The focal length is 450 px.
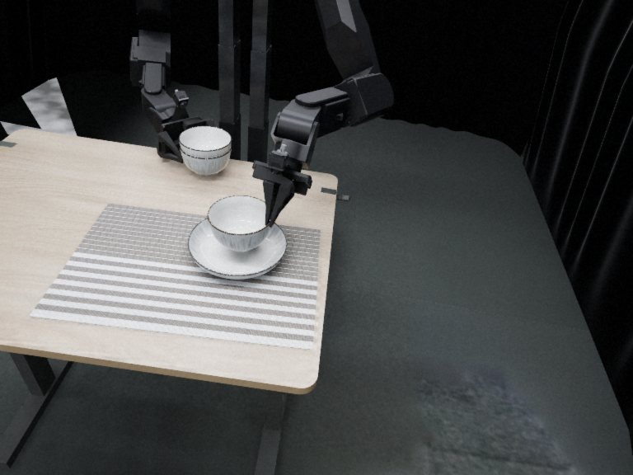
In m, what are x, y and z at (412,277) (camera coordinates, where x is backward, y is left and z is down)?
(-1.851, -0.393, 0.164)

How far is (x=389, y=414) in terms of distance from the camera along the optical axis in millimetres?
1376

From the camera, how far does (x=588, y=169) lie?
1.84 metres

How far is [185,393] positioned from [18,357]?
0.45 m

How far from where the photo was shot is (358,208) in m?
2.18

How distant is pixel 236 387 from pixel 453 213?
138.5 cm

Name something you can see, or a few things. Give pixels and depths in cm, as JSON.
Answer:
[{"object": "white bowl", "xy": [240, 228], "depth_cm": 85.7}]

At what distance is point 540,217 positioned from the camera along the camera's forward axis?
2.30 m

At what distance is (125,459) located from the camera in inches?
46.84

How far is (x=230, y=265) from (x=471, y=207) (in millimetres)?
1760

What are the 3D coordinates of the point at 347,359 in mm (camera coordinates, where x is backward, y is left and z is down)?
(-1511, -103, 406)

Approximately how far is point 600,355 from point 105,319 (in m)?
1.68

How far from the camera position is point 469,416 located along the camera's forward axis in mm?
1403

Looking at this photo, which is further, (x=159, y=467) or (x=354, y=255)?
(x=354, y=255)

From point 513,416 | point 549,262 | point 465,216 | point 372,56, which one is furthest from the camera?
point 465,216

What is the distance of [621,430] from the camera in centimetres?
142.7

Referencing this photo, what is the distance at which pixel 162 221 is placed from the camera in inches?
35.78

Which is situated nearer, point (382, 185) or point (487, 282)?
point (487, 282)
